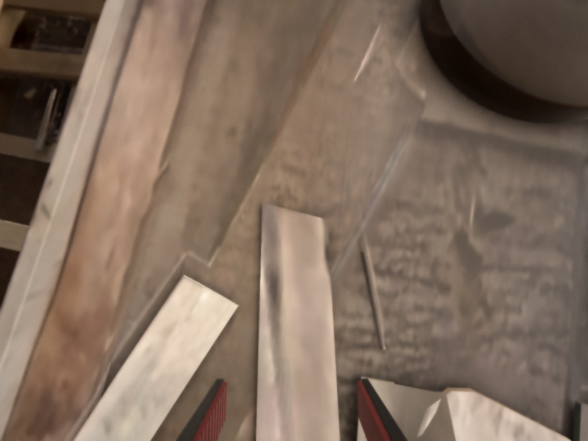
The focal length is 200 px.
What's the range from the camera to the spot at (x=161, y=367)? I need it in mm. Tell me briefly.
164 millimetres or so.

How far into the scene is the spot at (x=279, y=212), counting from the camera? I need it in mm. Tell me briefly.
182 millimetres from the camera.

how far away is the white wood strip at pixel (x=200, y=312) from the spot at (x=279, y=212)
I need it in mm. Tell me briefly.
Somewhere around 110 millimetres.

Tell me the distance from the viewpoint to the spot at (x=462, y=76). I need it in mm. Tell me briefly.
Roughly 184 millimetres from the viewpoint.

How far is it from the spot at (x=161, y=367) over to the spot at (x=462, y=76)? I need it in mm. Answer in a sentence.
It comes to 366 millimetres.

